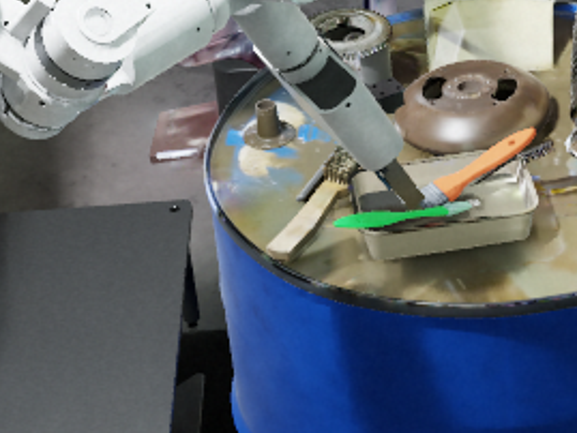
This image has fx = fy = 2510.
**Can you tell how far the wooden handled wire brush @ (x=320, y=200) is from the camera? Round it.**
2.5 metres

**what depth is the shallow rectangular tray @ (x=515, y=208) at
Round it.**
2.4 metres

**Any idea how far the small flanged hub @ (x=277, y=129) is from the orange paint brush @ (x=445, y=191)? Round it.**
0.2 metres

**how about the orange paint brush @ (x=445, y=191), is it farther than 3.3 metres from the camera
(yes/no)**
no

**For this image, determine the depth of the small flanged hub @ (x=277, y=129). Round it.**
2.6 metres

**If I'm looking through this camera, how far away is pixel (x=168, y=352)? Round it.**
2.6 metres

